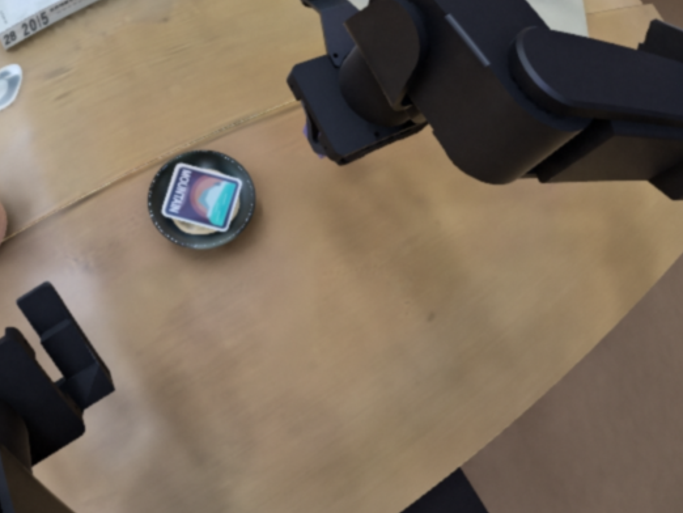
**Question:** Determine the distance from the spot at x=33, y=3 to the spot at x=313, y=134. (in m) Reply in plain English.
**Answer:** It's about 0.362 m.

**Question:** Is the dark glossy bowl located at x=164, y=224 more than 0.26 m from where the picture was taken? (Y/N)
**Answer:** Y.

**Question:** Is it more than 0.45 m from the camera to the spot at x=499, y=49? (Y/N)
**Answer:** N.

